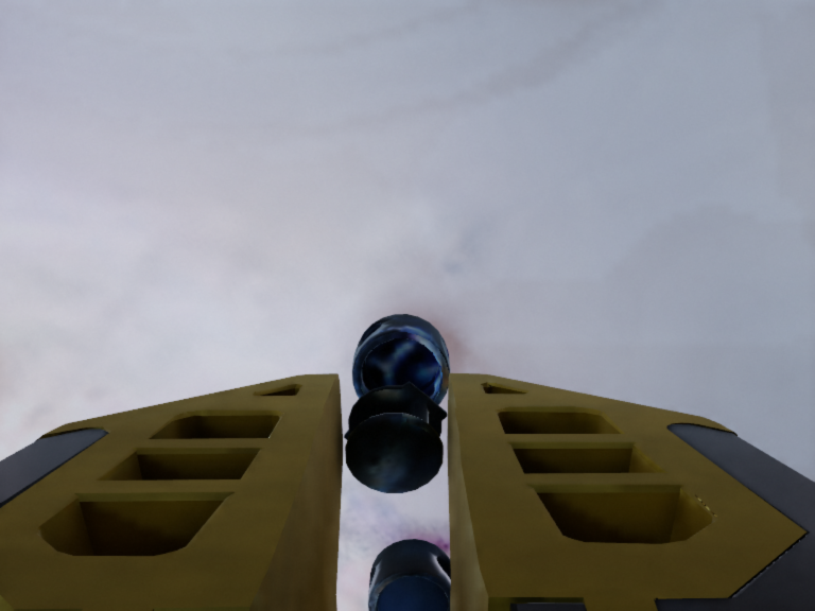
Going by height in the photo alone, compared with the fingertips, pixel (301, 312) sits higher.
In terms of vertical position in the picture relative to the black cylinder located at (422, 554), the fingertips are further up.
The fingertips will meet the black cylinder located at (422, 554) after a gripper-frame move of 5 millimeters to the right, 46 millimeters down and 16 millimeters forward.
